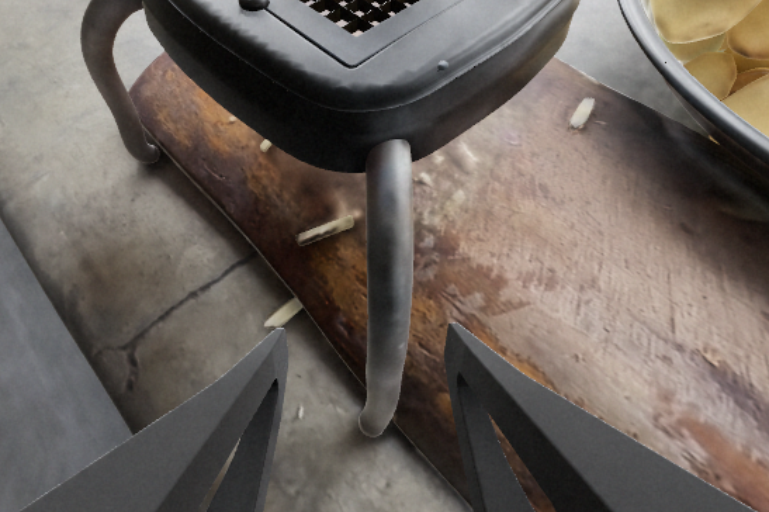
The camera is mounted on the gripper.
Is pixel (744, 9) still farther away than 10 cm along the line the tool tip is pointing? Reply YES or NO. YES
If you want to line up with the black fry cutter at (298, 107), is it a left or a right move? To line up with the black fry cutter at (298, 107), the gripper must shift left.
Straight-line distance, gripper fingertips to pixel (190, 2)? The straight-line distance between the gripper tips and pixel (190, 2) is 16 cm.
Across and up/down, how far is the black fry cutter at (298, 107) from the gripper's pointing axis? The sideways and vertical offset from the gripper's axis to the black fry cutter at (298, 107) is 2 cm left and 6 cm up.
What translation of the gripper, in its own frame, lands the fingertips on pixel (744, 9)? The hand-frame displacement from the fingertips to pixel (744, 9) is 28 cm right, 11 cm up and 22 cm forward.
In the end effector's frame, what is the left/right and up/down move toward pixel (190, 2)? The sideways and vertical offset from the gripper's axis to pixel (190, 2) is 7 cm left and 10 cm up.
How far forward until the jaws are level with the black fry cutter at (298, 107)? The forward offset of the black fry cutter at (298, 107) from the gripper's fingertips along the gripper's pointing direction is 5 cm.
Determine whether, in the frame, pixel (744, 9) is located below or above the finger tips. Pixel (744, 9) appears above the finger tips in the frame.
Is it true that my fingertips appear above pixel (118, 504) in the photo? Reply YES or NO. YES.
